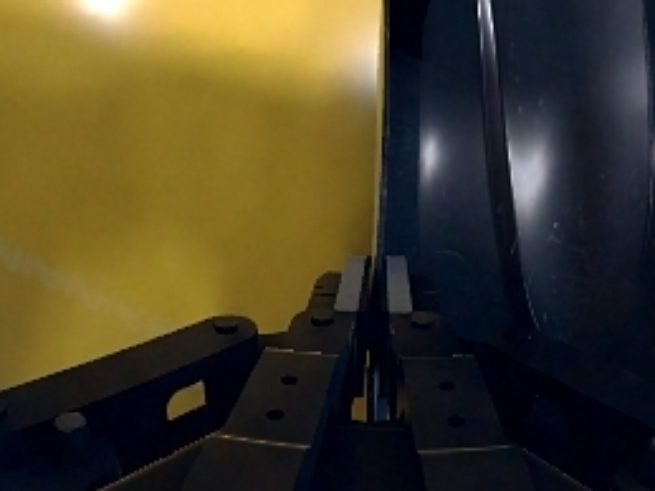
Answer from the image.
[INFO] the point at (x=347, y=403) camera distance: 12 cm
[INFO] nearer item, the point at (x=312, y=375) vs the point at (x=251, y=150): the point at (x=312, y=375)
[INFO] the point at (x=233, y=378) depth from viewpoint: 11 cm
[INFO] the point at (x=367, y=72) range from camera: 23 cm
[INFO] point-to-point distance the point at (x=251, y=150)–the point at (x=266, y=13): 6 cm
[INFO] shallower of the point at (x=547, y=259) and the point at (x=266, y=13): the point at (x=547, y=259)
